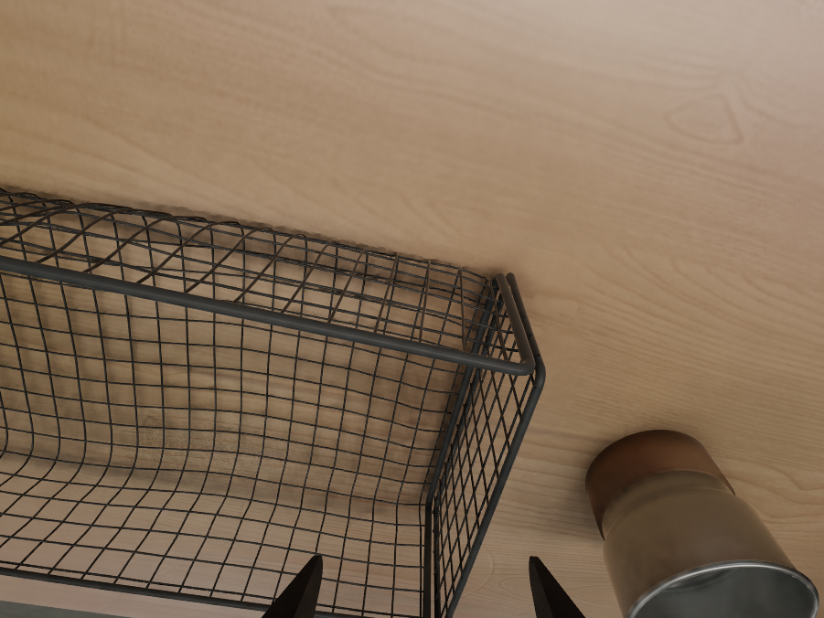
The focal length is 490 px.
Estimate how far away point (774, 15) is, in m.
0.166
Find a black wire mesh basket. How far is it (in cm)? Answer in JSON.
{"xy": [320, 327], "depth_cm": 13.1}
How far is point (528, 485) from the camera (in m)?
0.280
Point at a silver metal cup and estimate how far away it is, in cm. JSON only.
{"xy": [686, 554], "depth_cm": 19.5}
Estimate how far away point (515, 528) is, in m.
0.299
